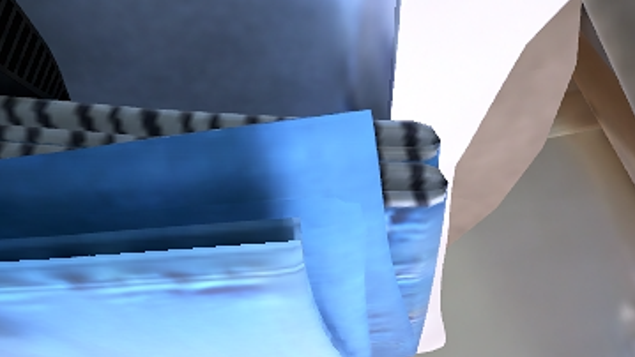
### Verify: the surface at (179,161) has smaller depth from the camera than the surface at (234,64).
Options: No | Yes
Yes

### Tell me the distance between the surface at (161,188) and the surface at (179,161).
1.0 cm

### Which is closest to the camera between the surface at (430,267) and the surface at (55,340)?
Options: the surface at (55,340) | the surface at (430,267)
the surface at (55,340)

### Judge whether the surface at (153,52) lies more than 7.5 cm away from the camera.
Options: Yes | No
Yes

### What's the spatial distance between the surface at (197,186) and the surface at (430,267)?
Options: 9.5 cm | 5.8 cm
9.5 cm

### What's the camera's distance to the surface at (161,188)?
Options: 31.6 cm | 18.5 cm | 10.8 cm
10.8 cm

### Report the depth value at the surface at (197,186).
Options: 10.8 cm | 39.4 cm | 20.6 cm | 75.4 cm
10.8 cm

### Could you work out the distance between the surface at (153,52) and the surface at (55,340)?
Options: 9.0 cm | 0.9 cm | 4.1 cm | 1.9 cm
9.0 cm

